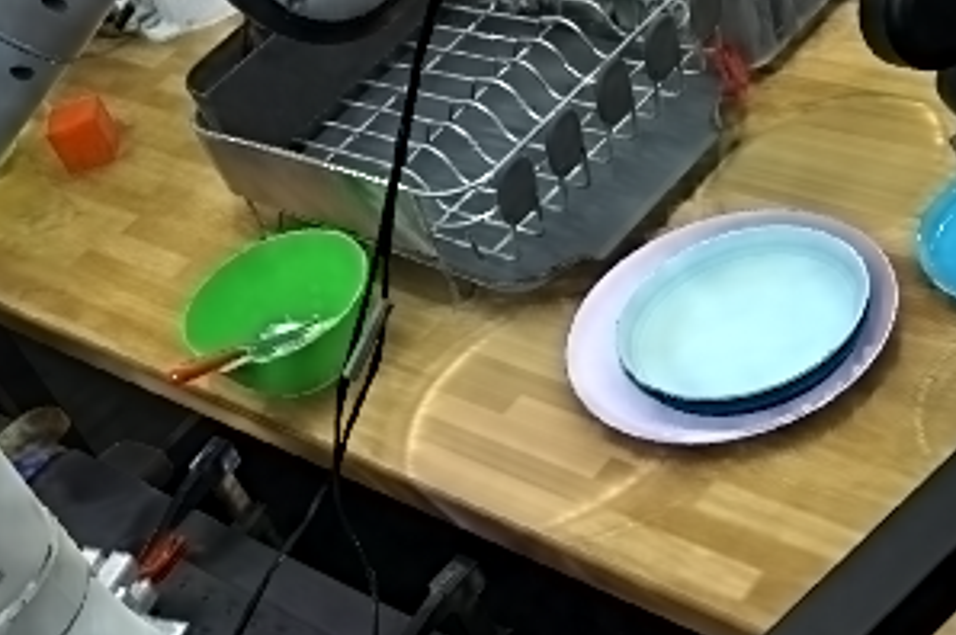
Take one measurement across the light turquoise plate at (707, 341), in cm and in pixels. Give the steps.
Real size ≈ 18.7 cm
Opposite edges: (616, 355), (865, 272)
Size in the image = √((865 - 616)² + (355 - 272)²) = 262 px
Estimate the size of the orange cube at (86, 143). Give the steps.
Real size ≈ 6.8 cm
Opposite edges: (67, 104), (98, 166)
Size in the image = √((98 - 67)² + (166 - 104)²) = 69 px
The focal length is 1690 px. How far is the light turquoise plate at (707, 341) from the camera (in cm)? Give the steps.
Depth = focal length × real size / size in the image = 1690 × 18.7 / 262 = 120.6 cm
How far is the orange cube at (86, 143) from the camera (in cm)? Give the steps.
Depth = focal length × real size / size in the image = 1690 × 6.8 / 69 = 166.6 cm
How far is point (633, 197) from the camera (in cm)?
135.8
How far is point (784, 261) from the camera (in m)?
1.26
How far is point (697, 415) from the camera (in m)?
1.19
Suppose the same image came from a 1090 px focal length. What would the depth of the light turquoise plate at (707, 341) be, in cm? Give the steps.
Depth = focal length × real size / size in the image = 1090 × 18.7 / 262 = 77.8 cm
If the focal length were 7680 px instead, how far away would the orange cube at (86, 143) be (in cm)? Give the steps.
Depth = focal length × real size / size in the image = 7680 × 6.8 / 69 = 756.9 cm
